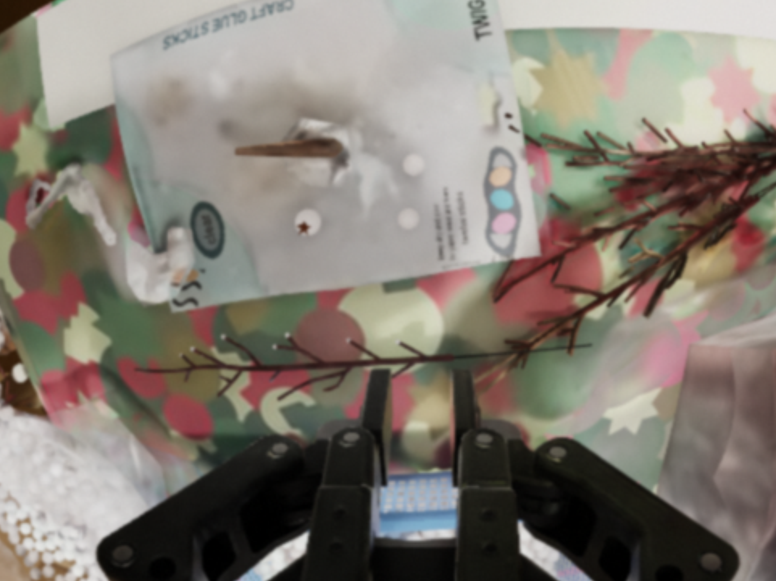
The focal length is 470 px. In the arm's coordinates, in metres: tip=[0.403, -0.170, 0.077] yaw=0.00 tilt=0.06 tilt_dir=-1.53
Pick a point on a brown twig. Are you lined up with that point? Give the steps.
Brown twig: pixel (367, 362)
Where the gripper would land: (422, 290)
Error right in the image ≈ -0.030 m
Error up in the image ≈ -0.036 m
Image right, in the arm's axes = (cos(yaw), sin(yaw)) = (cos(0.00), sin(0.00)) = (1.000, 0.000)
Image up, in the arm's axes = (-sin(yaw), cos(yaw)) = (0.000, 1.000)
Move = error right × image right + error up × image up = -0.030 × (1.000, 0.000) + (-0.036) × (0.000, 1.000) = (-0.030, -0.036) m
Target = tip + move = (0.403, -0.170) + (-0.030, -0.036) = (0.373, -0.206) m
Length of the move = √((-0.030)² + (-0.036)²) = 0.047 m
Lined up (within 0.02 m)? 0.047 ≥ 0.02, so no
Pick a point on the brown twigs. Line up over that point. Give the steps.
Brown twigs: pixel (739, 175)
Where the gripper would land: (422, 290)
Error right in the image ≈ 0.163 m
Error up in the image ≈ 0.071 m
Image right, in the arm's axes = (cos(yaw), sin(yaw)) = (cos(0.00), sin(0.00)) = (1.000, 0.000)
Image up, in the arm's axes = (-sin(yaw), cos(yaw)) = (0.000, 1.000)
Move = error right × image right + error up × image up = 0.163 × (1.000, 0.000) + 0.071 × (0.000, 1.000) = (0.163, 0.071) m
Target = tip + move = (0.403, -0.170) + (0.163, 0.071) = (0.566, -0.099) m
Length of the move = √(0.163² + 0.071²) = 0.178 m
Lined up before moving (within 0.02 m)? 0.178 ≥ 0.02, so no
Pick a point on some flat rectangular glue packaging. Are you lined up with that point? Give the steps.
Flat rectangular glue packaging: pixel (175, 91)
Where the gripper would land: (422, 290)
Error right in the image ≈ -0.121 m
Error up in the image ≈ 0.108 m
Image right, in the arm's axes = (cos(yaw), sin(yaw)) = (cos(0.00), sin(0.00)) = (1.000, 0.000)
Image up, in the arm's axes = (-sin(yaw), cos(yaw)) = (0.000, 1.000)
Move = error right × image right + error up × image up = -0.121 × (1.000, 0.000) + 0.108 × (0.000, 1.000) = (-0.121, 0.108) m
Target = tip + move = (0.403, -0.170) + (-0.121, 0.108) = (0.282, -0.062) m
Length of the move = √((-0.121)² + 0.108²) = 0.162 m
Lined up (within 0.02 m)? 0.162 ≥ 0.02, so no
